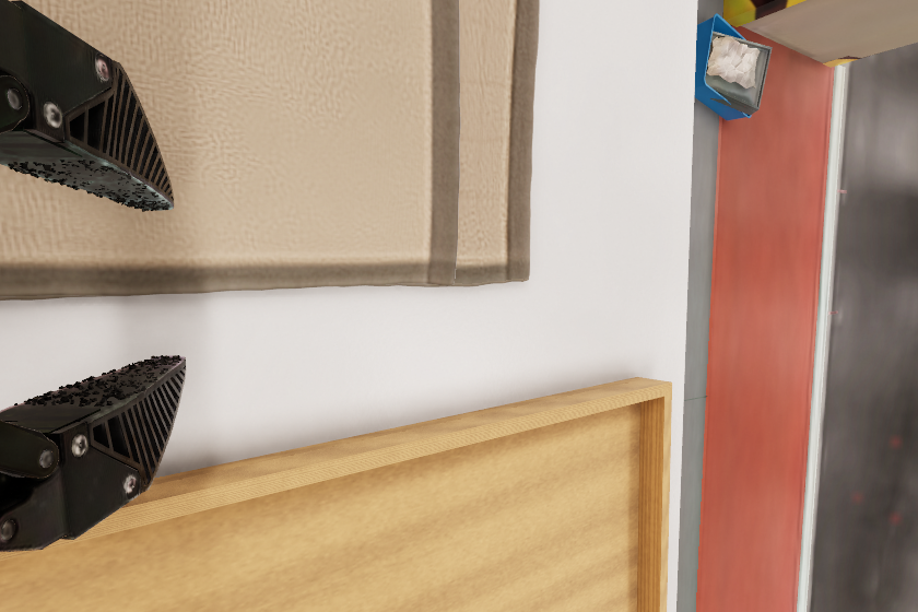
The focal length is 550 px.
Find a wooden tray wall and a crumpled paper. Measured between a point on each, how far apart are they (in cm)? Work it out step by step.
Wooden tray wall: at (210, 489), depth ~ 20.7 cm
Crumpled paper: at (722, 63), depth ~ 165.5 cm
Offset across the image ~ 139.1 cm
Depth offset = 165.5 - 20.7 = 144.8 cm
Total distance = sqrt(offset across the image**2 + depth offset**2) = sqrt(139.1**2 + 144.8**2) = 200.8 cm
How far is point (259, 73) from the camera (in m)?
0.223
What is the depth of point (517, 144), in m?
0.298
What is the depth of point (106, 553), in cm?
20.7
